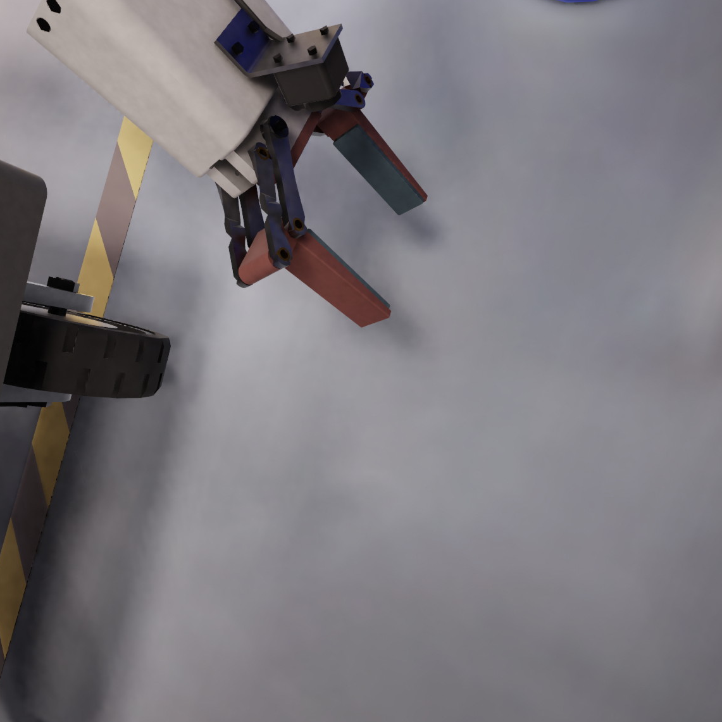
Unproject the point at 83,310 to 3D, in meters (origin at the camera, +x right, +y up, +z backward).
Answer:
(-0.200, 0.037, -0.413)

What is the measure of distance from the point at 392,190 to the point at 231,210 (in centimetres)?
11.0

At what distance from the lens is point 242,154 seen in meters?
0.24

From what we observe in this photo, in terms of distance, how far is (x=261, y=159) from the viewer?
242mm

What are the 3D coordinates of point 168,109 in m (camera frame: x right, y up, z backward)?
(-0.076, 0.100, -0.225)

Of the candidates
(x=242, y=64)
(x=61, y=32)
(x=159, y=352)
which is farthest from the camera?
(x=159, y=352)

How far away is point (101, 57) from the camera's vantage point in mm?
213

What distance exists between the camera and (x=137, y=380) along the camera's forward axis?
15.48 inches

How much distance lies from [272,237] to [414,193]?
0.407 feet

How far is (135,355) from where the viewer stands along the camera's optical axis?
386 millimetres

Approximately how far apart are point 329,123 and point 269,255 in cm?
11.3

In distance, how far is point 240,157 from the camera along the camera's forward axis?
240 mm

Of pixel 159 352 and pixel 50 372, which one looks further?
pixel 159 352

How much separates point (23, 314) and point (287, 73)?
222 millimetres

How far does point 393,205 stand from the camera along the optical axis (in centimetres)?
34.3

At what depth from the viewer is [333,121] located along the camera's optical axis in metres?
0.31

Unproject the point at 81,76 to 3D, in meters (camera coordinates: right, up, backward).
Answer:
(-0.110, 0.112, -0.223)

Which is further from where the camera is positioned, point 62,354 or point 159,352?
point 159,352

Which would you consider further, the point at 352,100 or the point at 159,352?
the point at 159,352

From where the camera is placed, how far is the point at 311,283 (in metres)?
0.28

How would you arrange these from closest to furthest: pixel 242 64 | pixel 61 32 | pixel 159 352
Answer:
pixel 61 32
pixel 242 64
pixel 159 352

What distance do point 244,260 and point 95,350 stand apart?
16.1cm

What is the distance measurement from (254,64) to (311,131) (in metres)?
0.04
